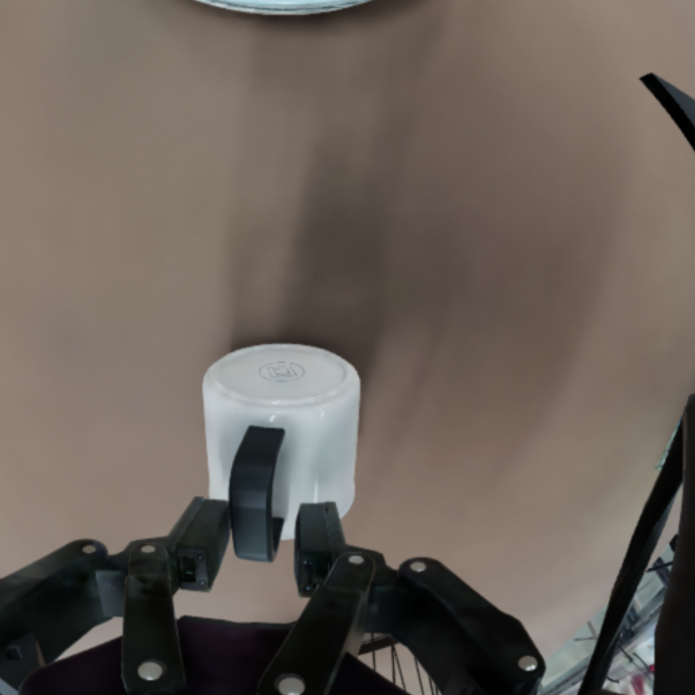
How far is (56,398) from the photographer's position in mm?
238

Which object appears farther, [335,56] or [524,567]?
[524,567]

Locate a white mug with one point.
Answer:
(270,394)

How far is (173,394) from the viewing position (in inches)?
9.85

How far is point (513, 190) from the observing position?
0.739ft

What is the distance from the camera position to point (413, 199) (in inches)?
8.68

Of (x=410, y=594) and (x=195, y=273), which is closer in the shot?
(x=410, y=594)

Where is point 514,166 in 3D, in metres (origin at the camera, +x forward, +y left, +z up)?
(0.219, -0.109, 0.113)

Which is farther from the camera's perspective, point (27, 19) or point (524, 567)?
point (524, 567)

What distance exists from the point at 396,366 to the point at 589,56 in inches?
10.58

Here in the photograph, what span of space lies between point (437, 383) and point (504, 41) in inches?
9.30

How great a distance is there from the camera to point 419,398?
0.909 feet

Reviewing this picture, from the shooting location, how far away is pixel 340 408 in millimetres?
184

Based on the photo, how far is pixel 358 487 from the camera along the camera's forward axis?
12.02 inches

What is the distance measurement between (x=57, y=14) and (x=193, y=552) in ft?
1.00

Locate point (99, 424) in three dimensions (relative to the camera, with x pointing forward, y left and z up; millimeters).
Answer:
(252, 186, -59)

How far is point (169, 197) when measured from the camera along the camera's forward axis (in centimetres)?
19.9

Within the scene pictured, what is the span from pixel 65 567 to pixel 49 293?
20.4 cm
